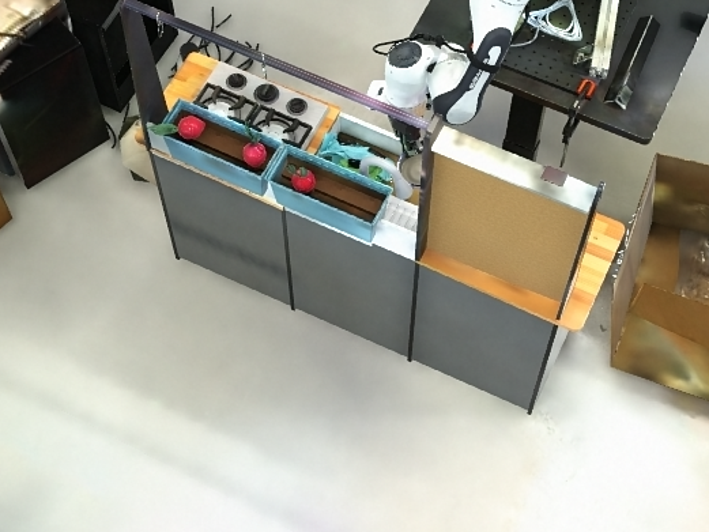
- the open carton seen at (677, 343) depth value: 3.36 meters.
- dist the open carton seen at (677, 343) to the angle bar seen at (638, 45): 0.76 meters.
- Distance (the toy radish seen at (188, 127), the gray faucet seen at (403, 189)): 0.49 meters.
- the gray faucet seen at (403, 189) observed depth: 2.93 meters.
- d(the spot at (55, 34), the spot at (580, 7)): 1.32 meters.
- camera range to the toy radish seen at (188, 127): 2.99 meters.
